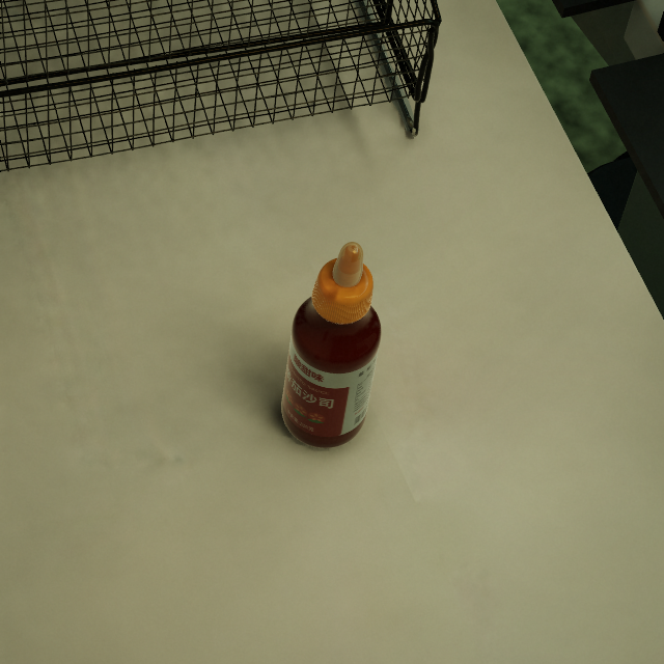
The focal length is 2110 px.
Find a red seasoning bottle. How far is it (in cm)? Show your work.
Location: (330, 372)
Edge pixels: (286, 368), (373, 380)
Size in the image = sqrt((373 - 286)^2 + (380 - 368)^2) = 88 px
Actual size: about 5.0 cm
Distance = focal length * actual size / size in the image = 2110 * 5.0 / 88 = 119.9 cm
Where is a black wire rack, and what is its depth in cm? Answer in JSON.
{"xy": [388, 75], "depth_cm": 130.1}
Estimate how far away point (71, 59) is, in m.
1.38
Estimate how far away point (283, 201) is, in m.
1.33
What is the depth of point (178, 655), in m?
1.16
